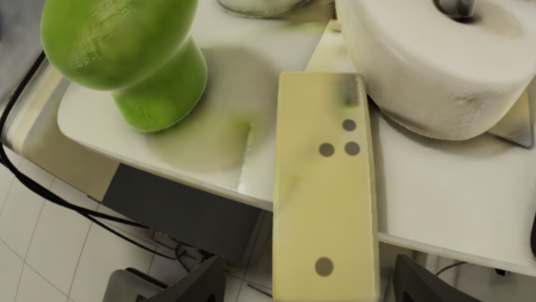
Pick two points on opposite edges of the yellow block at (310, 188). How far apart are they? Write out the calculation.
Physical size ≈ 4.1 cm
Endpoints: (274, 188), (375, 188)
Size in pixels = 375 − 274 = 101 px
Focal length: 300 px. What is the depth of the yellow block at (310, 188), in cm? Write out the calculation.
Distance from the camera = focal length × physical size ÷ size in pixels = 300 × 4.1 ÷ 101 = 12.2 cm
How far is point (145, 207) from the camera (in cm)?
38.5
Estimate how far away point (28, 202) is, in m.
1.012
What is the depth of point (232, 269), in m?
0.926
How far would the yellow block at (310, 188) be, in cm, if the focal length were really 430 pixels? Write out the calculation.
Distance from the camera = focal length × physical size ÷ size in pixels = 430 × 4.1 ÷ 101 = 17.5 cm
